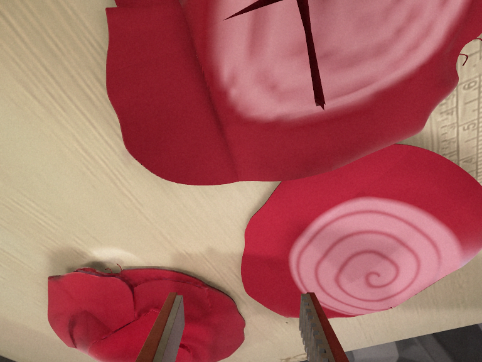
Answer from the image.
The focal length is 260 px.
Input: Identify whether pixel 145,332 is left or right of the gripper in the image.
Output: left
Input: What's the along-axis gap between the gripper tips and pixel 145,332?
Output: 5.7 centimeters
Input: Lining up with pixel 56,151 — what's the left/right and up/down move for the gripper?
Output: 10.7 centimeters to the left, then 7.4 centimeters up
